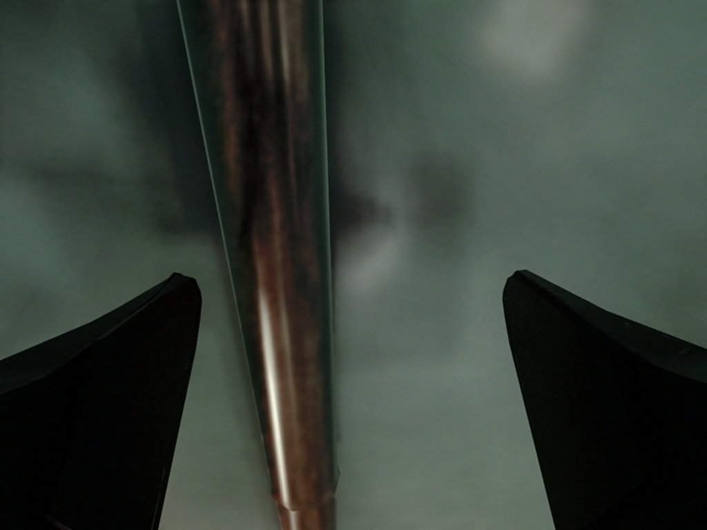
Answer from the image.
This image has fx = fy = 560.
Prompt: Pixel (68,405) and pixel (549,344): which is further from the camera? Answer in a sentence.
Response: Pixel (549,344) lies farther out.

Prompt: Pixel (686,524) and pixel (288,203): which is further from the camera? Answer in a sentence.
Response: Pixel (288,203) lies farther out.

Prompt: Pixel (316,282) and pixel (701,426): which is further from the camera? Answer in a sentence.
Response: Pixel (316,282) lies farther out.

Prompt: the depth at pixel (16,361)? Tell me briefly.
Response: 3.5 inches from the camera.

